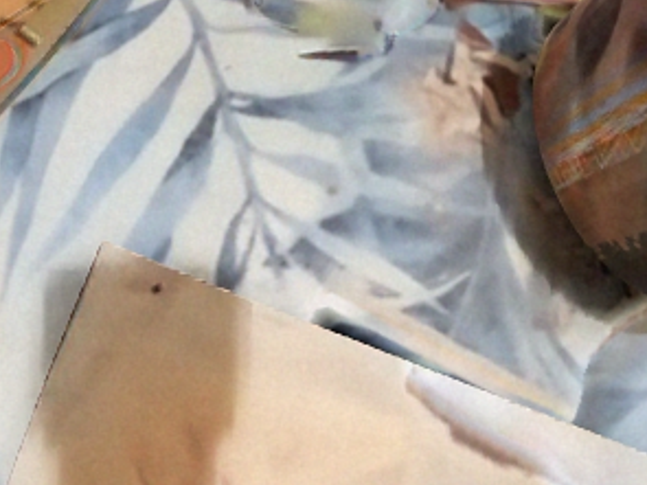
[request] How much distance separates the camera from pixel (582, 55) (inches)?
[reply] About 6.3 in.
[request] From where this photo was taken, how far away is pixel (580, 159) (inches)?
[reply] Roughly 6.6 in from the viewpoint.
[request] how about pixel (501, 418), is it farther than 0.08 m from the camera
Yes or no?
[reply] yes
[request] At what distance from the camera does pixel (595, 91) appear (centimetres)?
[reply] About 15.3 cm.
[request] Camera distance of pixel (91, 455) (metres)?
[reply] Somewhere near 0.151 m.
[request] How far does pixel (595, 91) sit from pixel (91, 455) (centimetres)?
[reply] Around 16.8 cm.
